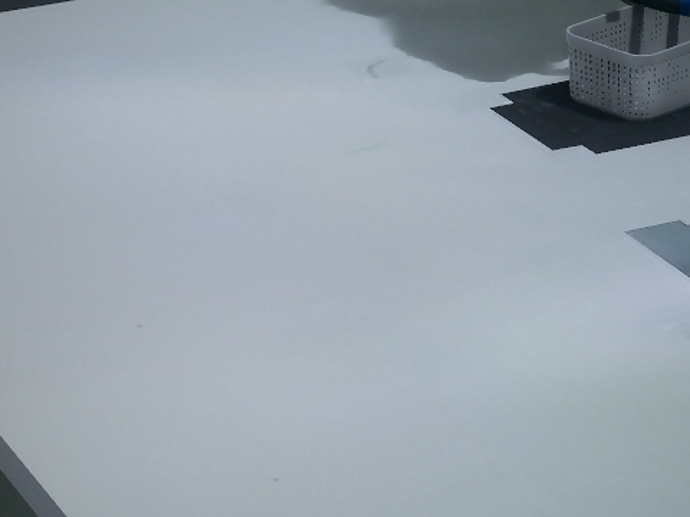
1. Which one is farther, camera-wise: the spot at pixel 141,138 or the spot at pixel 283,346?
The spot at pixel 141,138
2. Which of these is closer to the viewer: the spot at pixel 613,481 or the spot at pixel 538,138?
The spot at pixel 613,481
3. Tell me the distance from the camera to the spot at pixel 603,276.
Roughly 6.5ft
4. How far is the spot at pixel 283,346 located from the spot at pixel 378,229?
Roughly 0.6ft
